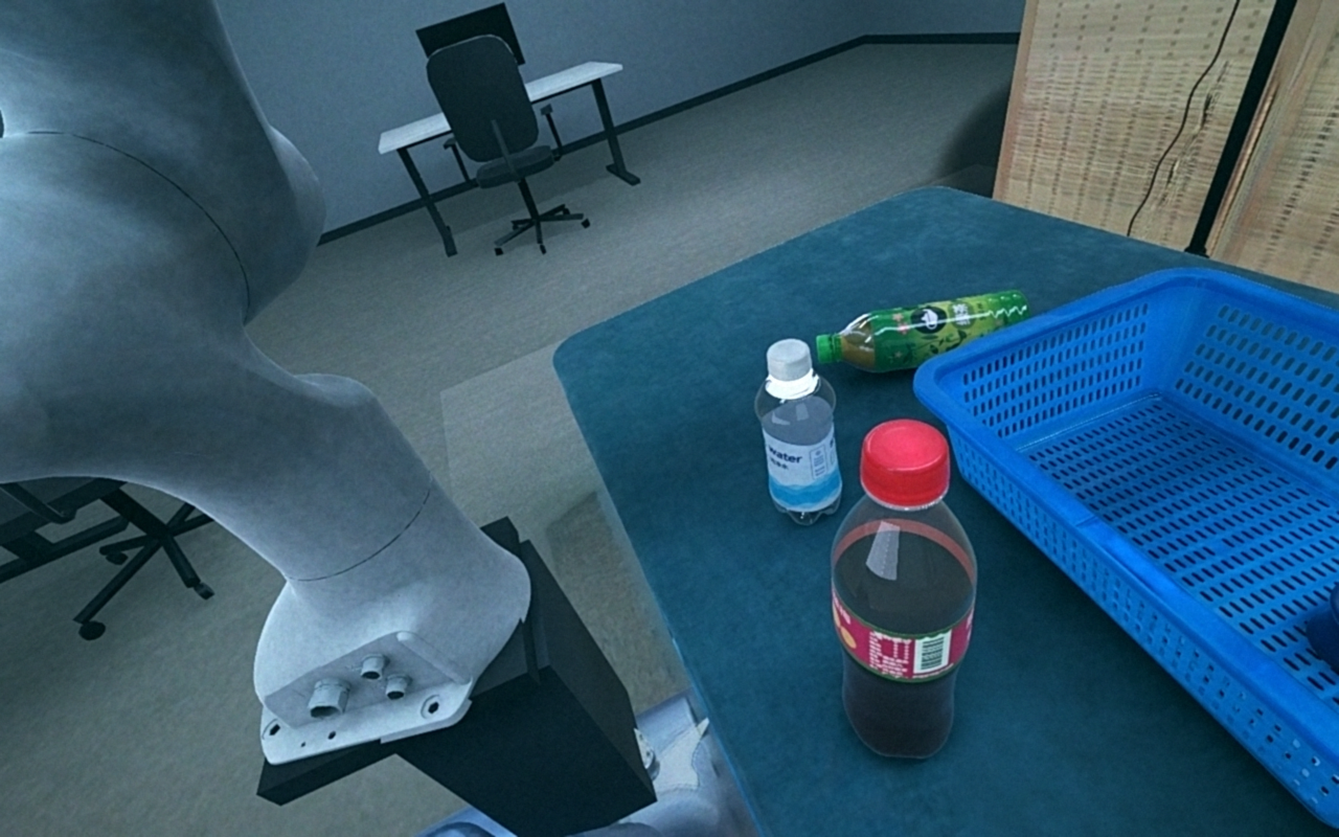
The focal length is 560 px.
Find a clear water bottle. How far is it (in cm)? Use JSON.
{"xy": [808, 484], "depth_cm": 44.2}
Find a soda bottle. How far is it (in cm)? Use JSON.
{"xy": [921, 634], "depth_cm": 23.4}
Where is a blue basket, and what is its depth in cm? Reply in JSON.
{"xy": [1206, 629], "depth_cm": 25.6}
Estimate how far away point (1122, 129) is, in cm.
117.0
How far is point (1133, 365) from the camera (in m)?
0.48
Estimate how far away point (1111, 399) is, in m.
0.49
